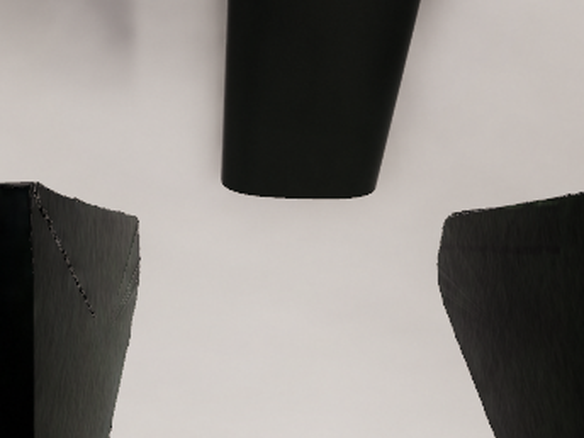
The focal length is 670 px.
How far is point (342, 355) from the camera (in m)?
0.23
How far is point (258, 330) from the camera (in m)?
0.22
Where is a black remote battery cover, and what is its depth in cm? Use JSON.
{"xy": [296, 58], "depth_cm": 14.1}
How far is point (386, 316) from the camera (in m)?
0.21
